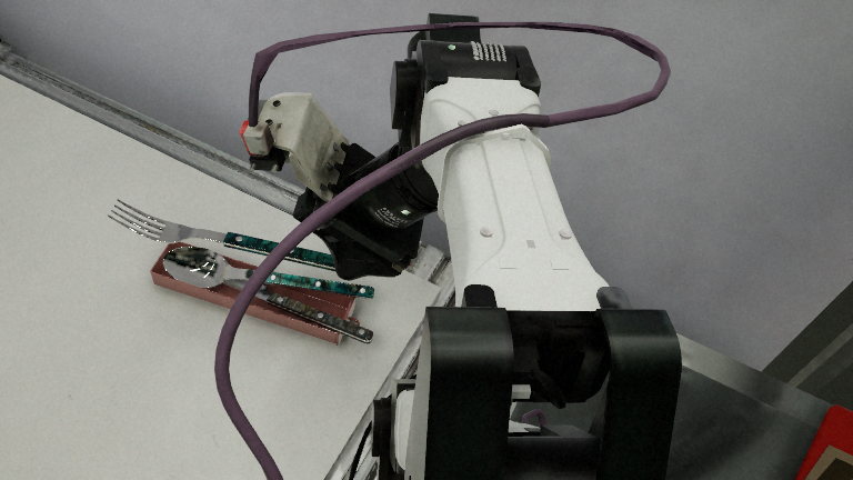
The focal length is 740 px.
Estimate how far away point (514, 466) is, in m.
0.29
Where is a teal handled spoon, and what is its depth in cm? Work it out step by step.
Pixel: (210, 273)
Endpoints: (165, 255), (235, 278)
Span in pixels = √((235 - 165)² + (278 - 255)²) = 74 px
Actual span ≈ 7.3 cm
Distance from the camera = focal length · actual span / span in pixels = 740 · 7.3 / 74 = 73.0 cm
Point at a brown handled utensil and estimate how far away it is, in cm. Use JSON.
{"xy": [302, 309], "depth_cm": 73.9}
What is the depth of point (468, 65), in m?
0.43
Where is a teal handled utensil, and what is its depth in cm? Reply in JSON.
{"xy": [174, 229], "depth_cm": 66.3}
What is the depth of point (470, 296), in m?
0.27
